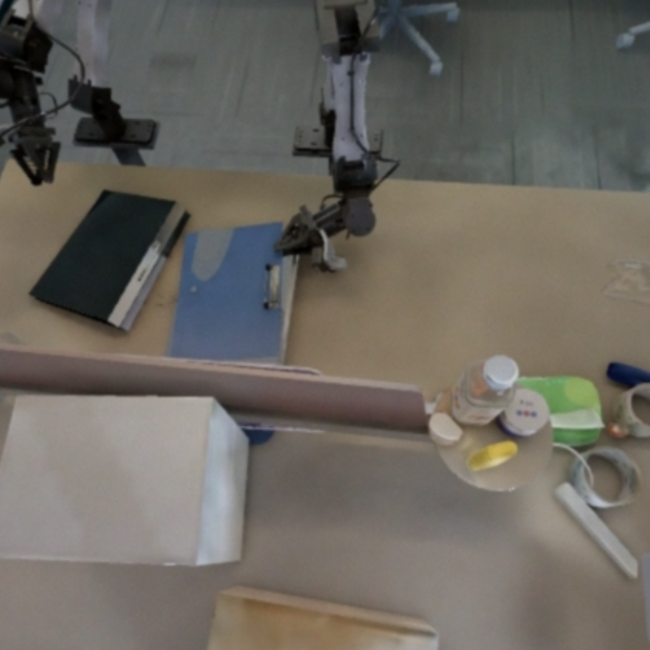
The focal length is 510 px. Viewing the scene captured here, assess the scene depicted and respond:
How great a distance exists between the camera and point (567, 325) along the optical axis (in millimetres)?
1025

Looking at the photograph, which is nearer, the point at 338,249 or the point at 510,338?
the point at 510,338

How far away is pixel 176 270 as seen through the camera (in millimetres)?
1107

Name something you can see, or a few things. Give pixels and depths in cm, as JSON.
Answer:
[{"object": "black folder", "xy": [118, 252], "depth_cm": 108.7}, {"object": "blue clipboard", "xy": [243, 325], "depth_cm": 99.9}, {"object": "clear plastic packaging", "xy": [647, 291], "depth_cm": 103.1}, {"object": "tea bottle", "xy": [474, 409], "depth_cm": 71.1}, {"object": "white box", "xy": [144, 471], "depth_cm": 64.6}]

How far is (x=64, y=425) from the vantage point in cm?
67.5

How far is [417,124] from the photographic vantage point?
7.359ft

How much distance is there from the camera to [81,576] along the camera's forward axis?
2.809 feet

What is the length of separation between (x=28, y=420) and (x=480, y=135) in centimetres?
208.1

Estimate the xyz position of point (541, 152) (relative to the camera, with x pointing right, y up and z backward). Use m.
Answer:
(0.882, 0.704, -2.157)

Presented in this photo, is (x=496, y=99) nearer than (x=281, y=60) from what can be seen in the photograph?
Yes

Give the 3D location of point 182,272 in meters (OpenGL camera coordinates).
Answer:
(-0.307, 0.112, -1.083)

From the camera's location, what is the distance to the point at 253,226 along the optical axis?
3.619 ft

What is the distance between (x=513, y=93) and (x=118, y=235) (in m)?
1.915

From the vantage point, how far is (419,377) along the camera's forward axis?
3.247ft

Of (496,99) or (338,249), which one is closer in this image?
(338,249)

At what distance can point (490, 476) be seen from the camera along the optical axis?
2.513 feet

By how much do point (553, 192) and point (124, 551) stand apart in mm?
1094

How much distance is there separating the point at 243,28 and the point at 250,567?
252.8 centimetres
